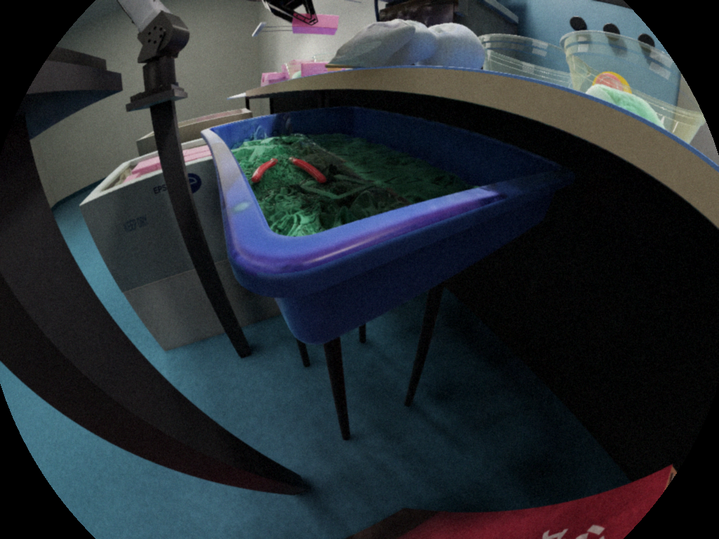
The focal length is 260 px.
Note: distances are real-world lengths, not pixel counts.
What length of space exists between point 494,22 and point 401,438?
881 mm

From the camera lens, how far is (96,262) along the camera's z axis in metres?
1.09

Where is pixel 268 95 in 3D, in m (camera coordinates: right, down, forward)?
(-0.619, -1.187, 1.418)

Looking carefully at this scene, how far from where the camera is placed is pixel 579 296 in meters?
0.53

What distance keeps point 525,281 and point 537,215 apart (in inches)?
24.09

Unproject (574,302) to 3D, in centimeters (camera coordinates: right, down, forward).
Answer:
(60.2, 9.3, 54.9)

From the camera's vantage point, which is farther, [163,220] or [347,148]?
[163,220]

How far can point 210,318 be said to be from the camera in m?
0.76

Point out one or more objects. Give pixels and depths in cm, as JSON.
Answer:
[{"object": "pink block", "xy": [329, 24], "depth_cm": 27.0}, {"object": "blue bin", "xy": [370, 276], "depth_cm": 10.6}]

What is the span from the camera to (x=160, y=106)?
291 millimetres

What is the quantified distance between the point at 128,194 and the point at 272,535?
87.7cm

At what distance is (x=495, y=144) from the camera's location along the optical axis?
0.24 m

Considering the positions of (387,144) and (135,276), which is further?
(135,276)

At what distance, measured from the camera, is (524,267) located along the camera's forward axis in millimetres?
688

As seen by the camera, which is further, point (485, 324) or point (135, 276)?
point (485, 324)

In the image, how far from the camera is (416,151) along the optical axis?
0.36 meters

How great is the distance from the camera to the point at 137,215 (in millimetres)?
463

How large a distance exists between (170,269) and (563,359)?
1200mm
